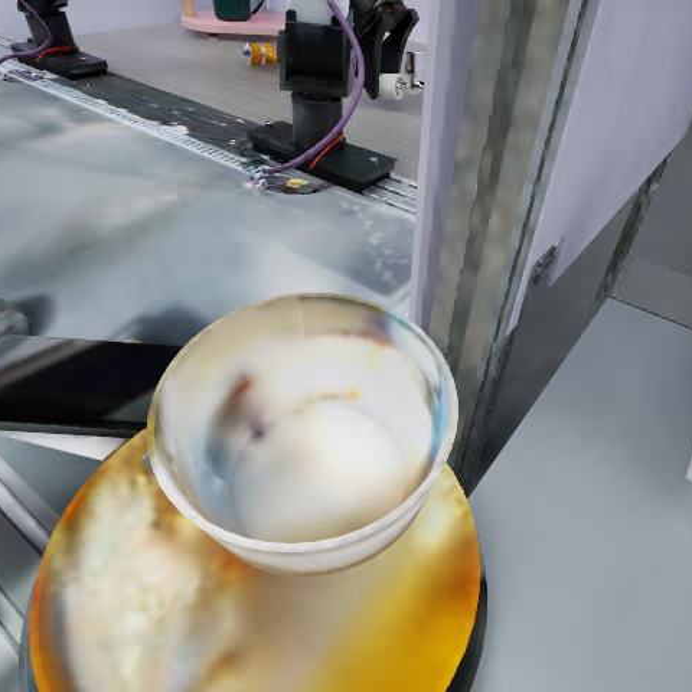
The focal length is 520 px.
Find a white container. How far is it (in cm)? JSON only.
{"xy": [352, 459], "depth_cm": 28.7}
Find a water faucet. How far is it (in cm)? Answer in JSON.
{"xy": [415, 72], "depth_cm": 81.2}
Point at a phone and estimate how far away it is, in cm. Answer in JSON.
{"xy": [124, 374], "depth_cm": 34.5}
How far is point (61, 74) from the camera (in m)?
0.880
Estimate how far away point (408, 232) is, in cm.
55.6
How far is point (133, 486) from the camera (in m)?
0.271
